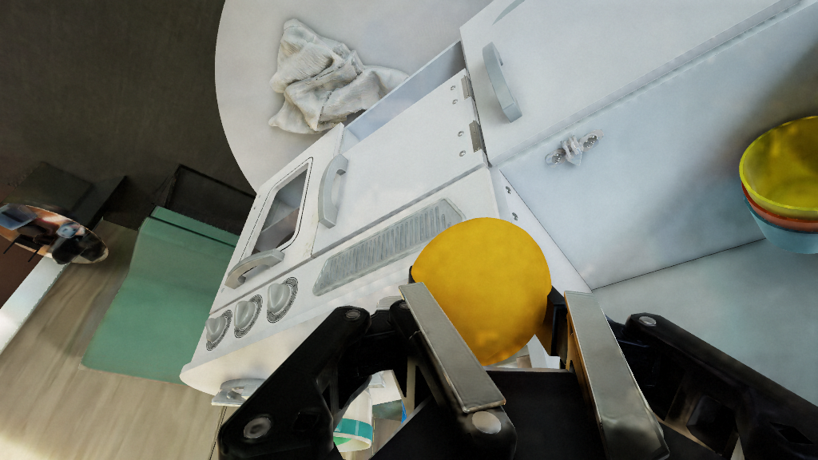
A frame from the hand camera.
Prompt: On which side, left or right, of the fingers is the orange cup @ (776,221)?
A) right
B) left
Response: A) right

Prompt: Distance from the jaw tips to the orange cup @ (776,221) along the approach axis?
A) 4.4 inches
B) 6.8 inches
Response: A) 4.4 inches

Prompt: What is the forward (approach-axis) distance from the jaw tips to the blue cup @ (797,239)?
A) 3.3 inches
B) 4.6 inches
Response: B) 4.6 inches

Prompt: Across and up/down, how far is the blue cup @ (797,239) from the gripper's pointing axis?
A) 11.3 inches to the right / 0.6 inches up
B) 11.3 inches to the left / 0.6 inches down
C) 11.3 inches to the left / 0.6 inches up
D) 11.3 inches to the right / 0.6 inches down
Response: D) 11.3 inches to the right / 0.6 inches down

